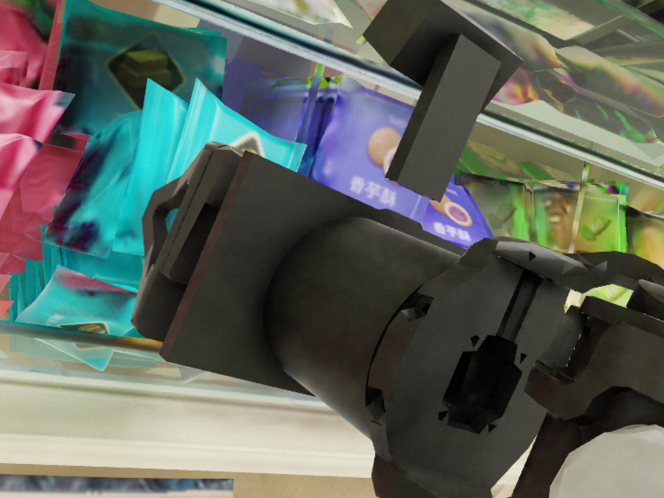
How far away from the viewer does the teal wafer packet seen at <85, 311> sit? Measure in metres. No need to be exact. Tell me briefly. Depth: 0.29 m.
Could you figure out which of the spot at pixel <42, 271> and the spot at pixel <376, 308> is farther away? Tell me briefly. The spot at pixel <42, 271>, by depth.
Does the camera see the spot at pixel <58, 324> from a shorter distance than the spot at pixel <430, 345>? Nope.
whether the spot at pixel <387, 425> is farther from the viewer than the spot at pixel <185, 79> Nope.
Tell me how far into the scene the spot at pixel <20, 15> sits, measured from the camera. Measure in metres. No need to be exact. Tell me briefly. Around 0.33 m.
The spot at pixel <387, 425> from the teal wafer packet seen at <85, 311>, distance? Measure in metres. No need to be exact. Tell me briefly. I get 0.15 m.
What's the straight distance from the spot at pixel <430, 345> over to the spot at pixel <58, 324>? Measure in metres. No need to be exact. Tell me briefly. That's roughly 0.18 m.
